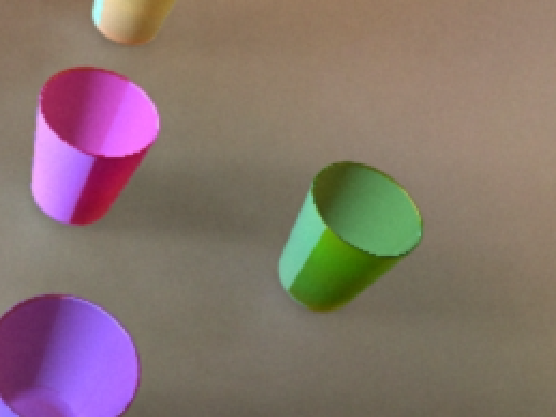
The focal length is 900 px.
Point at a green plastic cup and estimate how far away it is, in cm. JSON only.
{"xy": [346, 250], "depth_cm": 54.1}
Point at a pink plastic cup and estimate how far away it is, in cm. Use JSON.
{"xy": [89, 127], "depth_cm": 60.1}
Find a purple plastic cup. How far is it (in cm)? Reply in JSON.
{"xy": [84, 357], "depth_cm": 48.3}
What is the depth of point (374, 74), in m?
0.80
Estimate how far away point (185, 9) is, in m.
0.78
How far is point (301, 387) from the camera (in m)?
0.57
